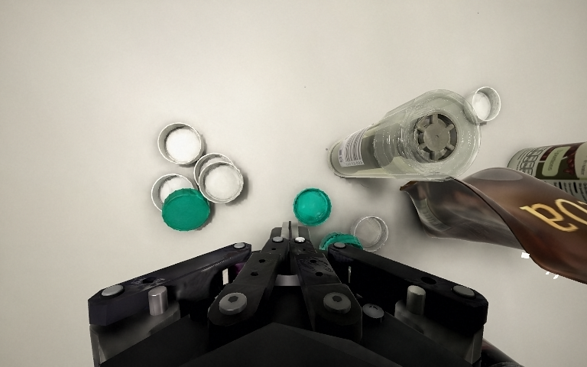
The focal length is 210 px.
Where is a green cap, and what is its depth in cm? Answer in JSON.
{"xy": [318, 210], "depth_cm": 23.3}
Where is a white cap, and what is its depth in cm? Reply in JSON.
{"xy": [221, 173], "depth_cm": 20.6}
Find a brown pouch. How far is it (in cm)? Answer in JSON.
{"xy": [509, 215], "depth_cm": 11.0}
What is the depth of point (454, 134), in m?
0.11
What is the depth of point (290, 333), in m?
0.02
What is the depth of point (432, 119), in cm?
11.0
